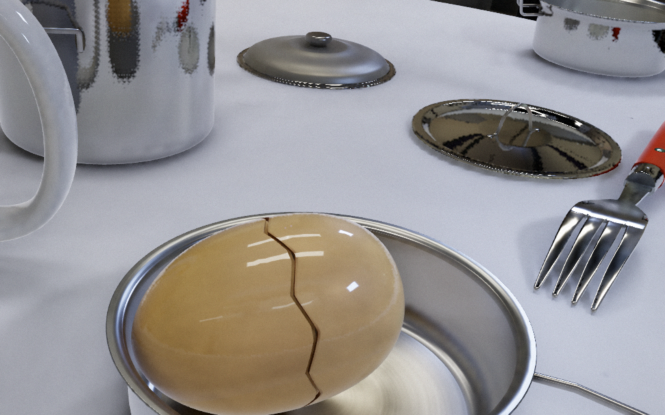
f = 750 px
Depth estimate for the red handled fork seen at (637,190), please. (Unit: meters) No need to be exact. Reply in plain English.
I'd estimate 0.30 m.
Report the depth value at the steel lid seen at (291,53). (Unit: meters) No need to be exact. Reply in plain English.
About 0.43 m from the camera.
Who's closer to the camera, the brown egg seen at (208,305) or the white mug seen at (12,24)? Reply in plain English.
That would be the brown egg.
